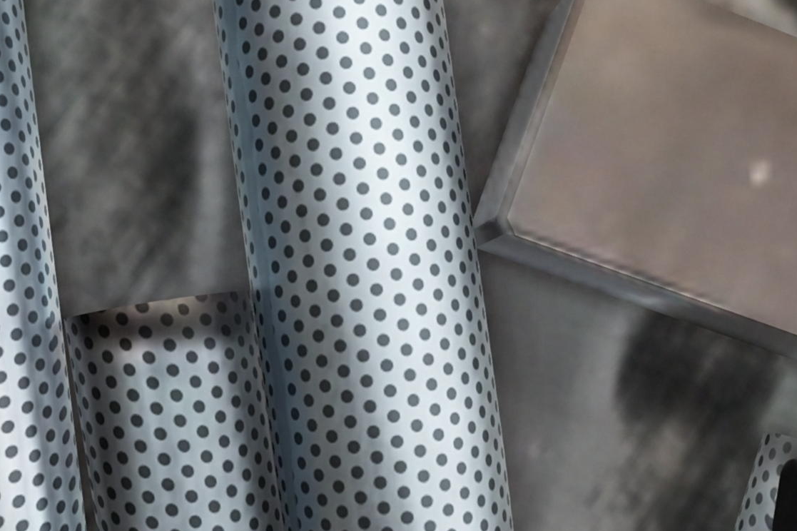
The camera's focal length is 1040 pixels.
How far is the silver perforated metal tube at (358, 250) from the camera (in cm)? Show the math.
Real size ≈ 4.9 cm
Endpoints: (247, 265), (475, 235)
Apparent size = √((475 - 247)² + (265 - 235)²) = 230 px
Distance = focal length · real size / apparent size = 1040 · 4.9 / 230 = 22.2 cm
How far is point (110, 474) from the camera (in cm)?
21.6
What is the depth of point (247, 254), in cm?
22.6
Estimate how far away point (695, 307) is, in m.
0.24
